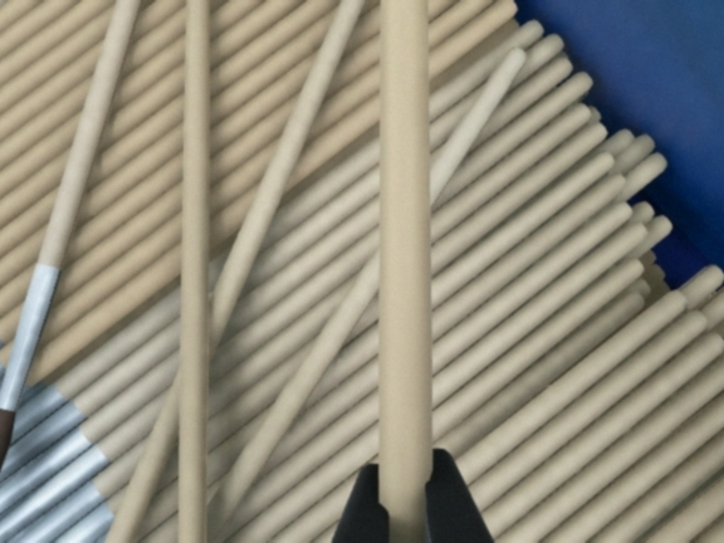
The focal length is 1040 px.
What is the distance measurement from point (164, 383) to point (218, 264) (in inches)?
1.26

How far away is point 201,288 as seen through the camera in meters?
0.244

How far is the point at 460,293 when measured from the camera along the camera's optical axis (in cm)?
25.2

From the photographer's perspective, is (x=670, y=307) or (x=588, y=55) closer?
(x=670, y=307)

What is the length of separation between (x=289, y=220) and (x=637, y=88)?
91mm

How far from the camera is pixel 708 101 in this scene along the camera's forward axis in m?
0.220

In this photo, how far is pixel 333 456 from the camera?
0.809 ft

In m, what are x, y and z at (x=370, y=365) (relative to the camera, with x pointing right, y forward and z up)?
(0.002, 0.250, -0.022)

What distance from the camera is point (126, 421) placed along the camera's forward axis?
0.830 feet

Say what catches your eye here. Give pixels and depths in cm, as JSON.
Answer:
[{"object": "paintbrush", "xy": [543, 171], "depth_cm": 25.7}]

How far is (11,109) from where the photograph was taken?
10.50 inches

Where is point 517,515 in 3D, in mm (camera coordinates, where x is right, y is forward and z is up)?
(34, 229, -54)

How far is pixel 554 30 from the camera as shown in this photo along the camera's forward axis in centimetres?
27.3

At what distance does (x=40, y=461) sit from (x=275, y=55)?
11.5 cm

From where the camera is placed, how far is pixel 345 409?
9.82 inches

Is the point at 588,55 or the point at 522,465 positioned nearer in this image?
the point at 522,465

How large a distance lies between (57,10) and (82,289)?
76 mm
